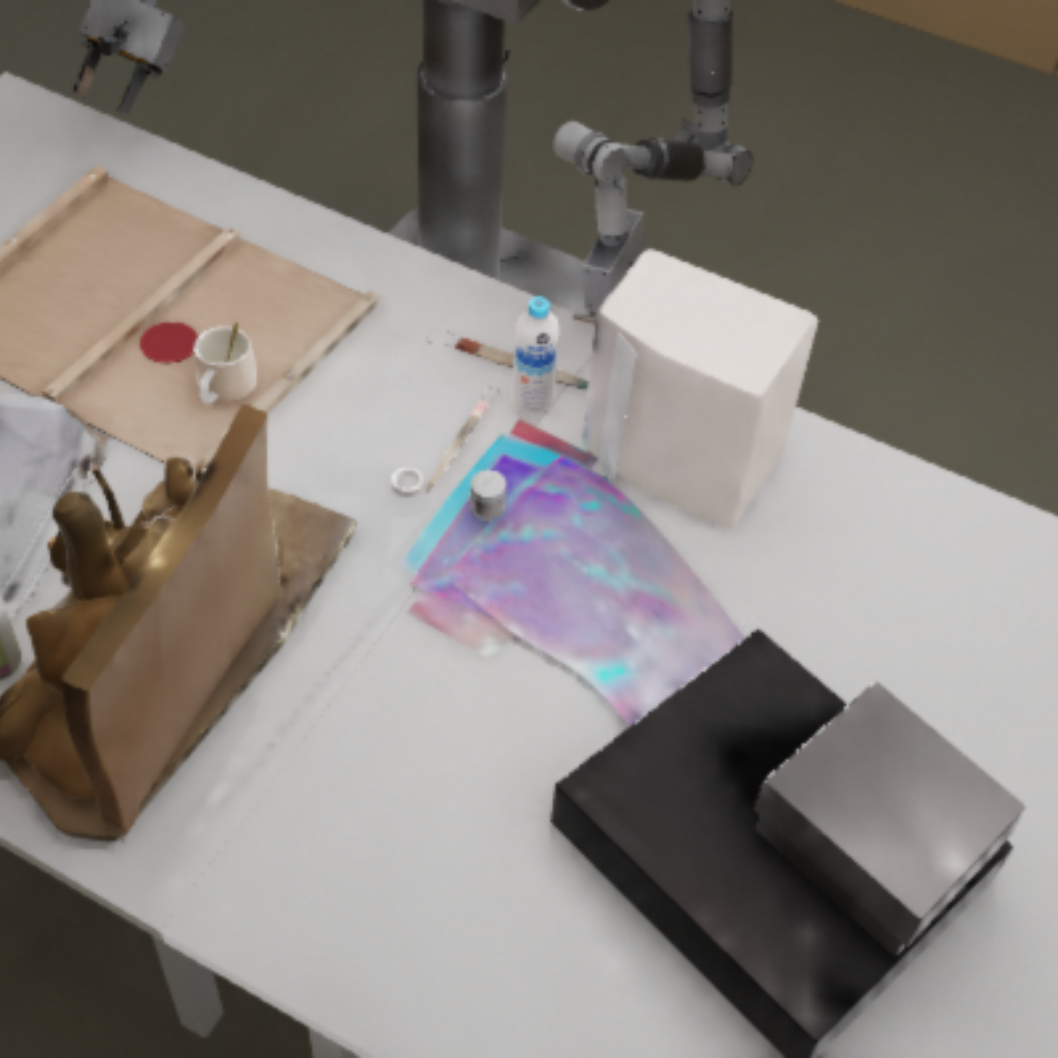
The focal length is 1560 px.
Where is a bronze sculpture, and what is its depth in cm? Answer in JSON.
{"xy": [88, 757], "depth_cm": 173.5}
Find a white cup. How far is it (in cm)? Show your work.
Location: (244, 379)
Endpoints: (226, 327), (226, 401)
Span in pixels = 401 − 327 = 74 px
True span ≈ 11.2 cm
Depth = focal length × true span ÷ span in pixels = 1560 × 11.2 ÷ 74 = 236.1 cm
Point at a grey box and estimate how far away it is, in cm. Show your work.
Location: (895, 853)
Endpoints: (806, 741), (965, 885)
Span in pixels = √((965 − 806)² + (885 − 741)²) = 215 px
True span ≈ 23.2 cm
Depth = focal length × true span ÷ span in pixels = 1560 × 23.2 ÷ 215 = 168.3 cm
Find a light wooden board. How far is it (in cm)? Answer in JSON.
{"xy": [91, 289], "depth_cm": 245.5}
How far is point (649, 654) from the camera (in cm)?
208.8
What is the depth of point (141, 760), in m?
1.835
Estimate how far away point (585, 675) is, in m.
2.059
